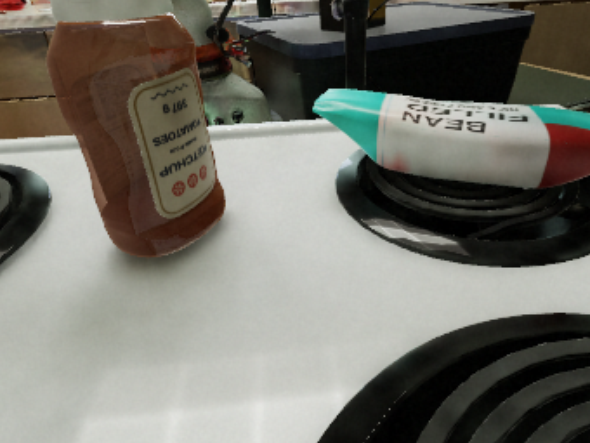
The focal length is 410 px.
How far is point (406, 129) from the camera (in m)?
0.26
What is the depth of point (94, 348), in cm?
18.2
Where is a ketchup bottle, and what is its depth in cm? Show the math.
Position in the image: (139, 92)
Endpoints: (114, 20), (160, 255)
Apparent span = sqrt((160 - 114)^2 + (255 - 20)^2) = 239 px
Actual span ≈ 11.9 cm
Distance = focal length * actual span / apparent span = 410 * 11.9 / 239 = 20.4 cm
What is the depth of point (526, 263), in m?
0.21
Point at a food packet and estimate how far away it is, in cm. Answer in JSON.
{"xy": [448, 131], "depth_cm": 25.0}
